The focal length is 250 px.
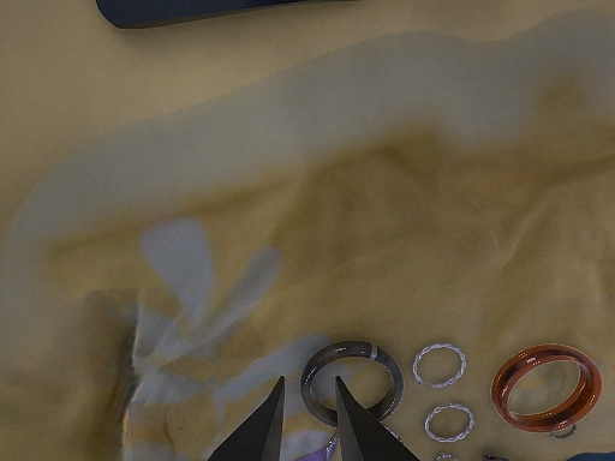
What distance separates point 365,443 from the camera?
10.2 cm

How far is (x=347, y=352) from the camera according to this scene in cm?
16.8

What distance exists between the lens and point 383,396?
191mm

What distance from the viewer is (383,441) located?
103 mm

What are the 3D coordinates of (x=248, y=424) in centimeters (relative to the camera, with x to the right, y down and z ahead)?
(-2.7, 9.0, 11.4)

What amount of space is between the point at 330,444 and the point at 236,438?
13.9 cm

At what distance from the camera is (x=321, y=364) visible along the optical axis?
0.170 m

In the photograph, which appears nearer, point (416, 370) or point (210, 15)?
point (210, 15)

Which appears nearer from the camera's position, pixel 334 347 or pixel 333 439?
pixel 334 347

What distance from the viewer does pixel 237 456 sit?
9.5cm

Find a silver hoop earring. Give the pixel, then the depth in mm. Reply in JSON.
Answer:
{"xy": [469, 429], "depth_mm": 198}

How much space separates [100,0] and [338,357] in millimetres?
237

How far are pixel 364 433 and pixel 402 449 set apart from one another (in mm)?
16

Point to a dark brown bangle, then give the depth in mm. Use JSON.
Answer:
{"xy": [374, 353], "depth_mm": 168}

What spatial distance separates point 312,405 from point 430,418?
0.315 ft

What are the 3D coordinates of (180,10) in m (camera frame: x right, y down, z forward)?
(-0.062, -0.108, 0.120)

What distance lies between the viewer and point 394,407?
180 millimetres

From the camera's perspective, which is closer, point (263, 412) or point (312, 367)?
point (263, 412)

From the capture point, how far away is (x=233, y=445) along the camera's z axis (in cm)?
10.1

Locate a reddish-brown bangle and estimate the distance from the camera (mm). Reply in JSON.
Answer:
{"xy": [590, 390], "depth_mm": 179}
